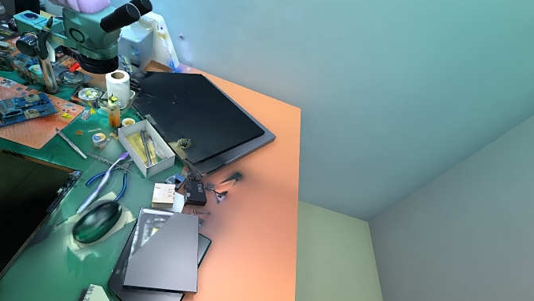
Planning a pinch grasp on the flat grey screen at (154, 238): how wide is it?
5.7 inches.
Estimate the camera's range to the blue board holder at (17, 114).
25.9 inches.
